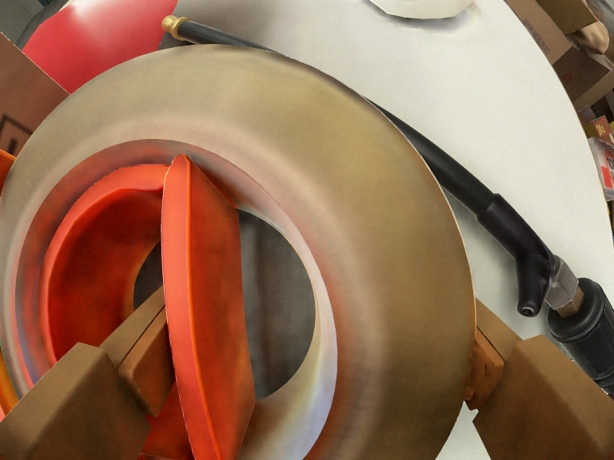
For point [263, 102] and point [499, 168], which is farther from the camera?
point [499, 168]
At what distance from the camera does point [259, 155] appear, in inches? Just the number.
1.6
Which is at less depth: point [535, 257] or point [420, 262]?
point [420, 262]
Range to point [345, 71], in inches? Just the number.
4.8
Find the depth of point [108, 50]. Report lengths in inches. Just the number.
5.4
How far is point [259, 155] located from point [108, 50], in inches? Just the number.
8.6
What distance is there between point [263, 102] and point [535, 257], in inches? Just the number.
4.5
